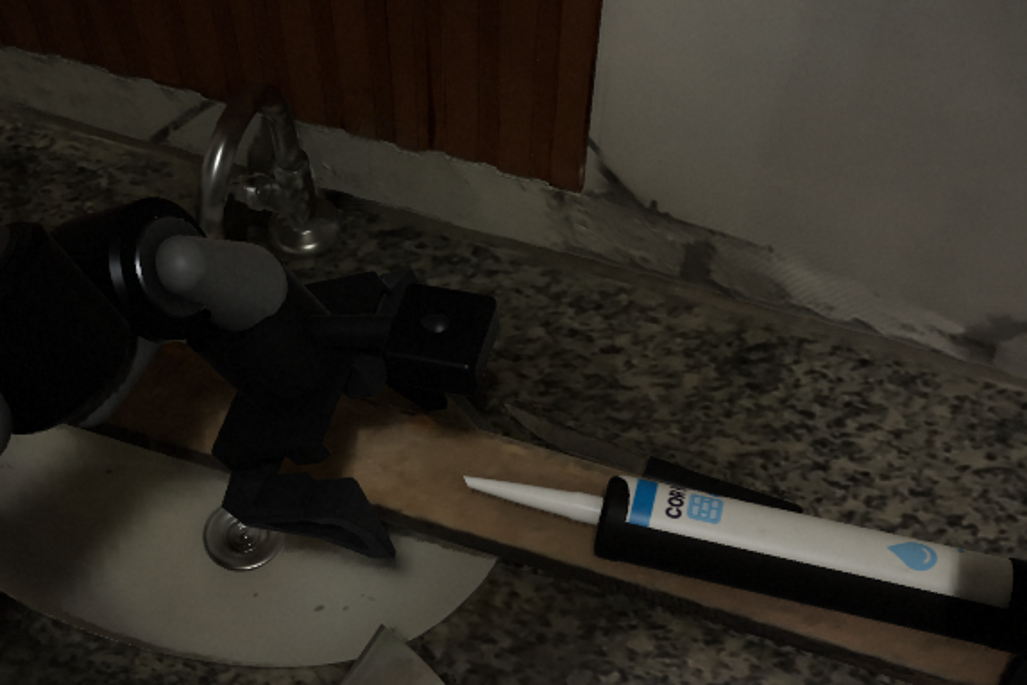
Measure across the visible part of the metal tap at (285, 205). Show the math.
Actual size ≈ 6.0 cm
Opposite edges: (271, 179), (313, 255)
Size in the image = sqrt((313 - 271)^2 + (255 - 179)^2) = 87 px
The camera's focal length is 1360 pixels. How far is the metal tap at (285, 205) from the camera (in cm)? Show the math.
Depth = focal length * actual size / size in the image = 1360 * 6.0 / 87 = 93.8 cm
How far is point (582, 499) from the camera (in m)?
0.788
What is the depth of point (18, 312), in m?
0.488
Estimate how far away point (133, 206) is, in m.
0.540
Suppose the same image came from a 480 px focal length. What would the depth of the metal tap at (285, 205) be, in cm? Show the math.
Depth = focal length * actual size / size in the image = 480 * 6.0 / 87 = 33.1 cm
